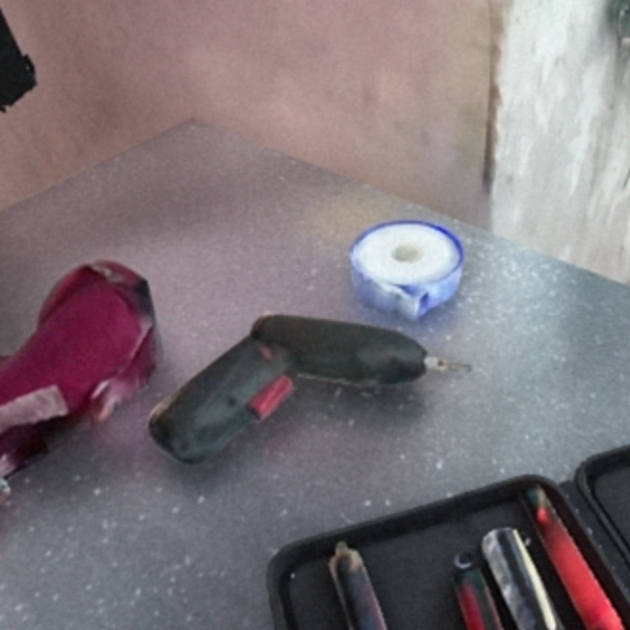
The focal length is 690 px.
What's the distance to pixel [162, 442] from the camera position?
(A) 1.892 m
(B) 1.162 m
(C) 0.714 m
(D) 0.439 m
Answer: D
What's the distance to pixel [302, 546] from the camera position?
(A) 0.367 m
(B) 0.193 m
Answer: A
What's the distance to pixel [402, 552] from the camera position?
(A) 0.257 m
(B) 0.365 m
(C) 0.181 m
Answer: B
